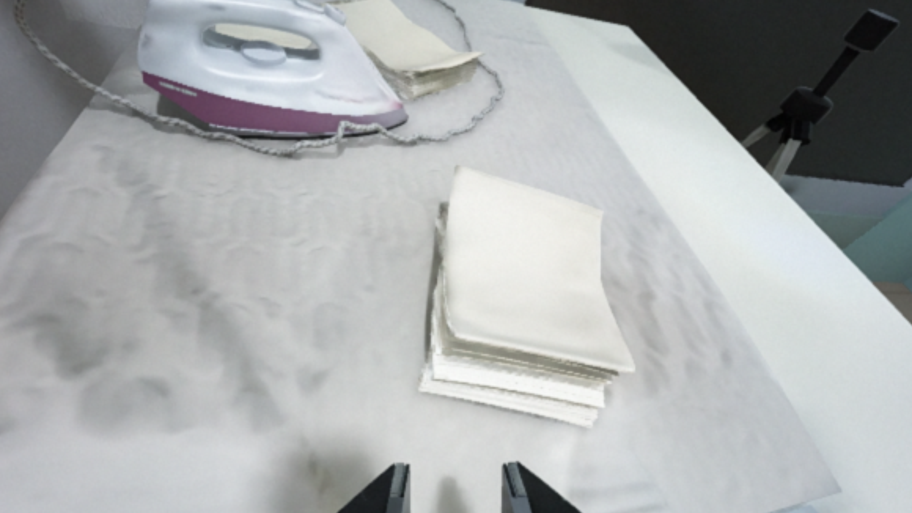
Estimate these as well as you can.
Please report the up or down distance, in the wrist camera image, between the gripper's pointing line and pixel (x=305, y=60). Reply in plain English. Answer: The gripper's vertical error to pixel (x=305, y=60), expressed in its own frame, is 26.4 cm up.
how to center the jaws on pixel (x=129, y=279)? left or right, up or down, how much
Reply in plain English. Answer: Along its own axes, the gripper should go toward pixel (x=129, y=279) by 21.9 cm left and 6.7 cm up.
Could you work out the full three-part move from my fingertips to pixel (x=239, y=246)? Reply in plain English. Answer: The move that takes the tool tip to pixel (x=239, y=246), in its own frame, is 16.1 cm left, 8.8 cm up and 17.9 cm forward.
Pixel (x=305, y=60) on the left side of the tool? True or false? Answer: True
